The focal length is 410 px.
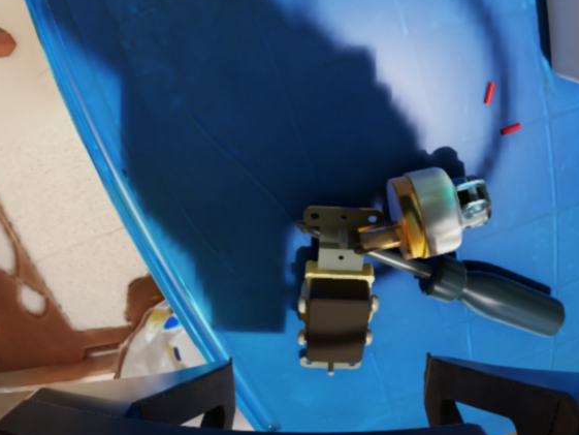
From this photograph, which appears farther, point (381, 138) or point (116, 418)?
point (381, 138)

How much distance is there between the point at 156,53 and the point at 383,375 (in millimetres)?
214

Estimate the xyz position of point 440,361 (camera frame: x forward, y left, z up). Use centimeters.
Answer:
(10.6, -4.2, -4.0)

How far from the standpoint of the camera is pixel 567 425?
0.158ft

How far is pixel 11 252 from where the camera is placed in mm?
821

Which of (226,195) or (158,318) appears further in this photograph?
(158,318)

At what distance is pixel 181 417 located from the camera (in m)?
0.072

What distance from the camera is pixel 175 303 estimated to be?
215 millimetres

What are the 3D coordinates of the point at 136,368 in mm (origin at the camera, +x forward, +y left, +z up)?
(597, 244, -239)

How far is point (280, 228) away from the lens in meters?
0.193

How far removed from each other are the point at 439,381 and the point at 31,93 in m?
0.810

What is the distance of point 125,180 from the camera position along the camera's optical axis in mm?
189

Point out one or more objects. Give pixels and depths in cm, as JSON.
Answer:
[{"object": "screwdriver", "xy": [512, 302], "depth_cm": 18.2}]

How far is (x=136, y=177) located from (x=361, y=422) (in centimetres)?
21.1

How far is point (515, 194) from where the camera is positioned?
180mm

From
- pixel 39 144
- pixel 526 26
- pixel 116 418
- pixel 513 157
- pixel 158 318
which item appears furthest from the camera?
pixel 39 144

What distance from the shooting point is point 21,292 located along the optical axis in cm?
87.7

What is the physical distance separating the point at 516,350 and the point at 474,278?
0.086 metres
